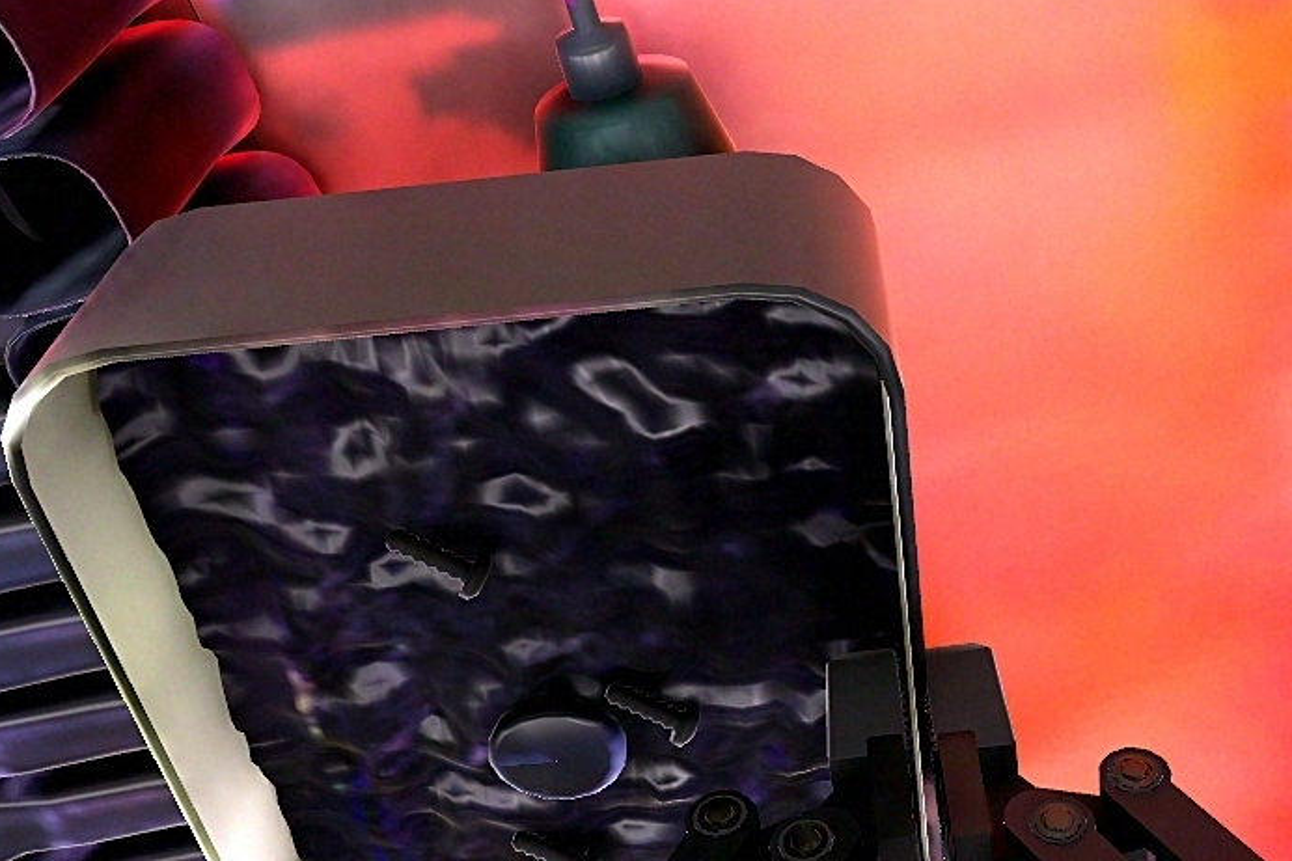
Operator: Seen from the camera, which is farther off, the electric screwdriver at (597, 101) or the small round cap at (552, 753)?
Robot: electric screwdriver
Operator: Can you tell how far the loose screw at (679, 724) is from the camera (centimetres)? No need to be exact. Number only.
Robot: 18
